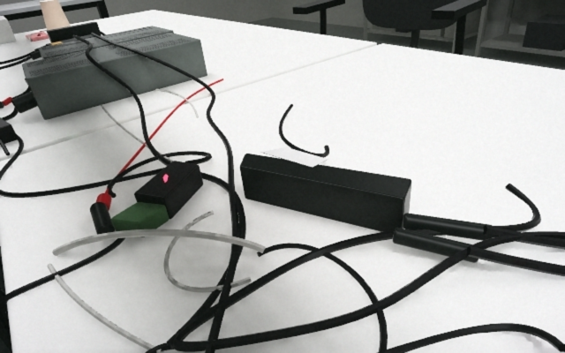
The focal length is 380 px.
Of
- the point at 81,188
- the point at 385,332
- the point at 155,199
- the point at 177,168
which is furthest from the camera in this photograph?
the point at 81,188

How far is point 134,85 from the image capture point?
55.8 centimetres

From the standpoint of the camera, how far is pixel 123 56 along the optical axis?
540 millimetres

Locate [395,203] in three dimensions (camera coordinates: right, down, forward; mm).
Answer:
(69, 17, 234)

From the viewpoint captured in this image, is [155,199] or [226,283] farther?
[155,199]

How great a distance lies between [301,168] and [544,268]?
155 millimetres

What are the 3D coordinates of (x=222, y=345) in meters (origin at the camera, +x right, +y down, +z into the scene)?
(-0.029, 0.083, 0.187)

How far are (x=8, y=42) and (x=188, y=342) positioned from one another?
1.335 m

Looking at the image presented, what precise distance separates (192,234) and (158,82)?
40.2cm

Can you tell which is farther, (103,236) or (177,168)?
(177,168)

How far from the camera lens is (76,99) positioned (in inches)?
20.49

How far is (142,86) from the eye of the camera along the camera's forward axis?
56.5 cm

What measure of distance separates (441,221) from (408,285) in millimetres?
48

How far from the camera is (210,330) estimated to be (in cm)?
19.4

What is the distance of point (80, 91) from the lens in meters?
0.520

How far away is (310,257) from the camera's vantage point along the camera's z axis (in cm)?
23.5

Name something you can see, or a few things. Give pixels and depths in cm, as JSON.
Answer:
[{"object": "power brick", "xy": [268, 177], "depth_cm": 27.6}]

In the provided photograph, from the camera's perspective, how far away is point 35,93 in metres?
0.491
